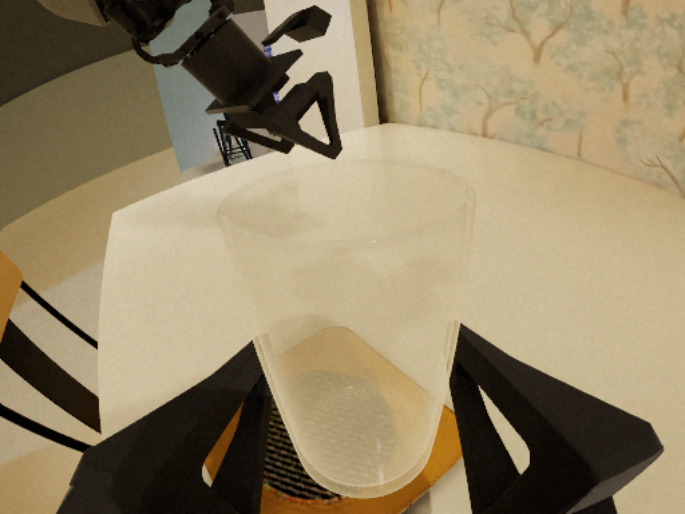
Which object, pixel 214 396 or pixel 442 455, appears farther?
pixel 442 455

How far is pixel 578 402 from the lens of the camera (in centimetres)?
4.7

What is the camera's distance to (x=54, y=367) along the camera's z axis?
1.380ft

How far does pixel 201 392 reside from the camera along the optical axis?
0.223 ft

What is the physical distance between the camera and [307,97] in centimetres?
22.7

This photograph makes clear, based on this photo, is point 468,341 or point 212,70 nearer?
point 468,341

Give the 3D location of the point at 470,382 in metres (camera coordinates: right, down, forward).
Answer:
(0.041, 0.040, 0.093)

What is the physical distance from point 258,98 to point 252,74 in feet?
0.10

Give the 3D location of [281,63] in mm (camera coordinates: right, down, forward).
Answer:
(-47, -150, 219)

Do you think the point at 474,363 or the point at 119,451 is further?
the point at 474,363

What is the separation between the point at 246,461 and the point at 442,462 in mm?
121

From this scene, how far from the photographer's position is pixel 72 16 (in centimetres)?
15.8

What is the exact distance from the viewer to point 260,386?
10.0cm

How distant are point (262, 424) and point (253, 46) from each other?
0.857 feet

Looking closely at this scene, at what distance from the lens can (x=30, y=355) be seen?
1.192ft

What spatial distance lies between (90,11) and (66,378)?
62.0 centimetres

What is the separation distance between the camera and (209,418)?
0.06m
